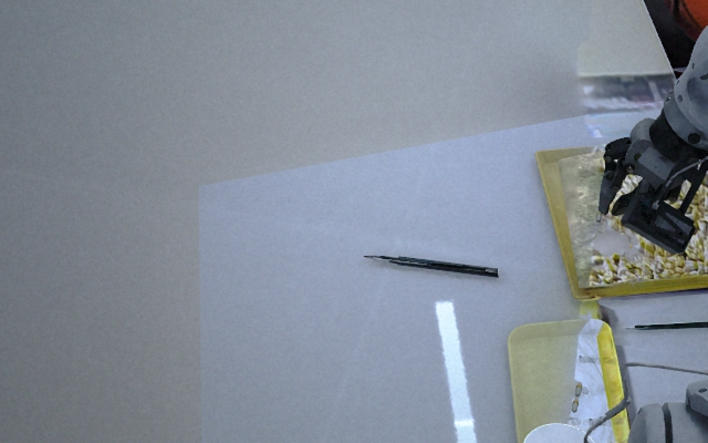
Input: Check whether the distance from the camera to the yellow rimmed tray near <548, 179> exceeds 1 m.
Output: yes
Input: What's the camera depth reading for the black rod near <489, 274> (m)? No need to be exact. Number only.
Output: 1.7
Input: Report the depth value at point <528, 338>. In m, please. No need to be exact. Number only.
Output: 1.6
Input: How far is point <578, 415> to the yellow rimmed tray near <548, 179> (m)? No need to be exact. Number only.
Output: 0.4
Input: Let me know the depth of point <578, 415>. In m, please. No need to be exact. Number only.
Output: 1.5
Input: What's the depth of point <669, 176> in this frame (m)? No need to be exact. Number only.
Output: 1.6
Input: What's the depth of point <685, 286> in this frame (m)? No need to be exact. Number only.
Output: 1.6
Input: Estimate depth: point <684, 150>. In m, please. No need to be exact. Number only.
Output: 1.6
